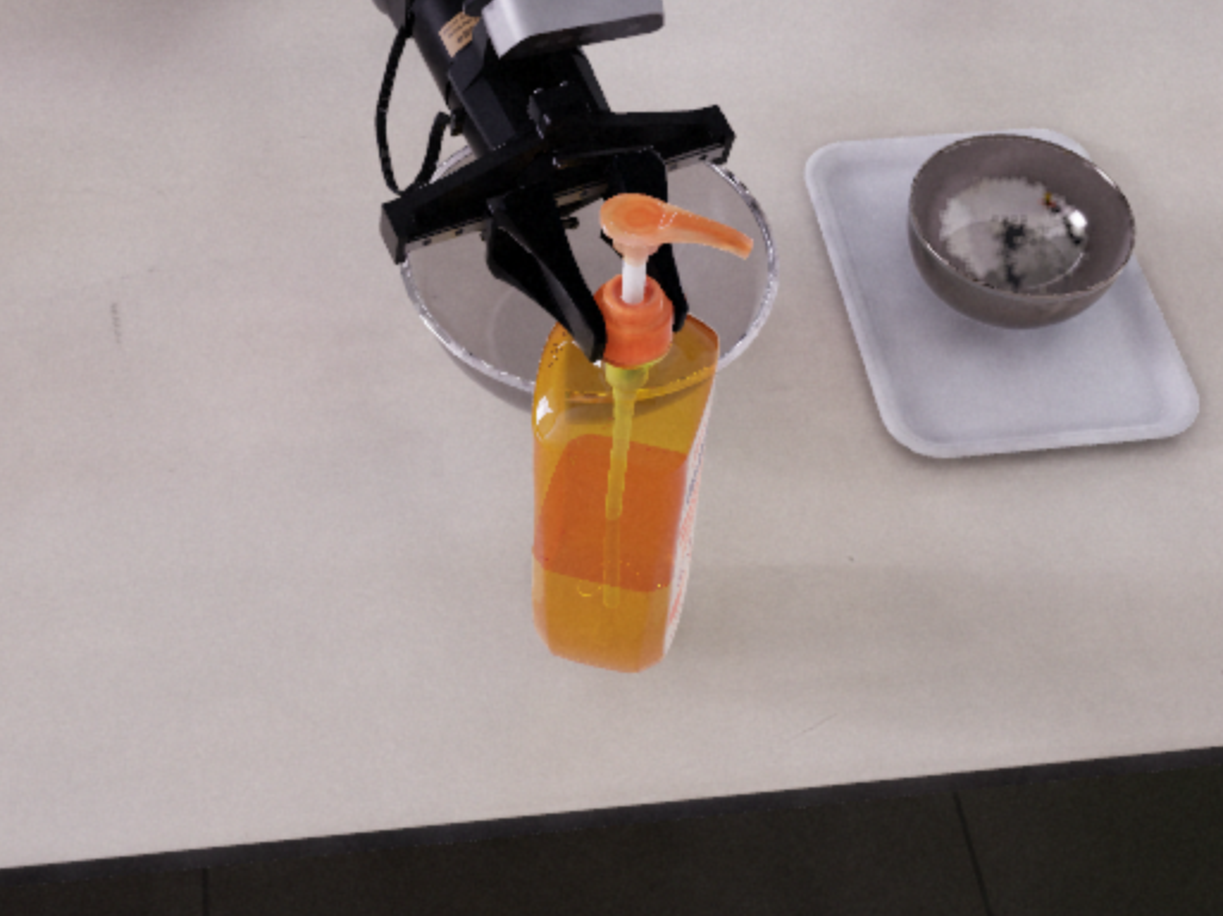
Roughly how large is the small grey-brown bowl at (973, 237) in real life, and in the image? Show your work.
Real span: about 13.7 cm
Opposite edges: (906, 214), (1132, 252)
Span in pixels = sqrt((1132 - 906)^2 + (252 - 214)^2) = 229 px
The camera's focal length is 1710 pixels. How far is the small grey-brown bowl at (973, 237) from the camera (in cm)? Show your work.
Depth = focal length * real span / span in pixels = 1710 * 13.7 / 229 = 102.3 cm
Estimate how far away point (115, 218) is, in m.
1.091
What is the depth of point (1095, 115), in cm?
118.4
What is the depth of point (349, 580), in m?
0.944
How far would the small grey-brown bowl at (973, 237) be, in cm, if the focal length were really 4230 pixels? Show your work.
Depth = focal length * real span / span in pixels = 4230 * 13.7 / 229 = 253.1 cm
